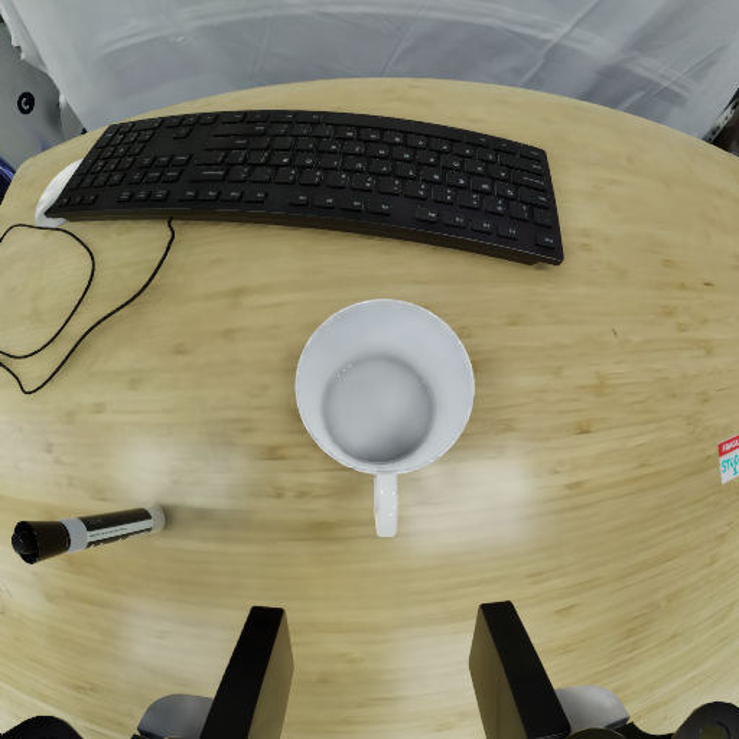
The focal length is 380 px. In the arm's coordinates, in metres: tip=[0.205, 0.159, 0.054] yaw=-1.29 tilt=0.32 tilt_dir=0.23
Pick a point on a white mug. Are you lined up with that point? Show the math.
White mug: at (365, 397)
Spot straight below the gripper: (370, 529)
Error right in the image: about -0.002 m
Error up in the image: about 0.079 m
Image right, in the arm's axes = (cos(yaw), sin(yaw)) = (cos(-1.29), sin(-1.29)) = (0.277, -0.961)
Image up, in the arm's axes = (-sin(yaw), cos(yaw)) = (0.961, 0.277)
Move = error right * image right + error up * image up = -0.002 * (0.277, -0.961) + 0.079 * (0.961, 0.277) = (0.075, 0.024) m
Goal = tip + move = (0.205, 0.159) + (0.075, 0.024) = (0.280, 0.183) m
Length of the move = sqrt(0.075^2 + 0.024^2) = 0.079 m
Lined up (within 0.02 m)? 0.079 >= 0.02, so no
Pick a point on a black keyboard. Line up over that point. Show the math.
Black keyboard: at (341, 181)
Spot straight below the gripper: (370, 529)
Error right in the image: about -0.020 m
Error up in the image: about 0.229 m
Image right, in the arm's axes = (cos(yaw), sin(yaw)) = (cos(-1.29), sin(-1.29)) = (0.277, -0.961)
Image up, in the arm's axes = (-sin(yaw), cos(yaw)) = (0.961, 0.277)
Move = error right * image right + error up * image up = -0.020 * (0.277, -0.961) + 0.229 * (0.961, 0.277) = (0.215, 0.083) m
Goal = tip + move = (0.205, 0.159) + (0.215, 0.083) = (0.420, 0.242) m
Length of the move = sqrt(0.215^2 + 0.083^2) = 0.230 m
Lined up to begin with (within 0.02 m)? 0.230 >= 0.02, so no
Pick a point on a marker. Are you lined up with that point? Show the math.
Marker: at (116, 526)
Spot straight below the gripper: (370, 529)
Error right in the image: about -0.134 m
Error up in the image: about -0.001 m
Image right, in the arm's axes = (cos(yaw), sin(yaw)) = (cos(-1.29), sin(-1.29)) = (0.277, -0.961)
Image up, in the arm's axes = (-sin(yaw), cos(yaw)) = (0.961, 0.277)
Move = error right * image right + error up * image up = -0.134 * (0.277, -0.961) + (-0.001) * (0.961, 0.277) = (-0.038, 0.128) m
Goal = tip + move = (0.205, 0.159) + (-0.038, 0.128) = (0.167, 0.287) m
Length of the move = sqrt((-0.038)^2 + 0.128^2) = 0.134 m
Lined up (within 0.02 m)? 0.134 >= 0.02, so no
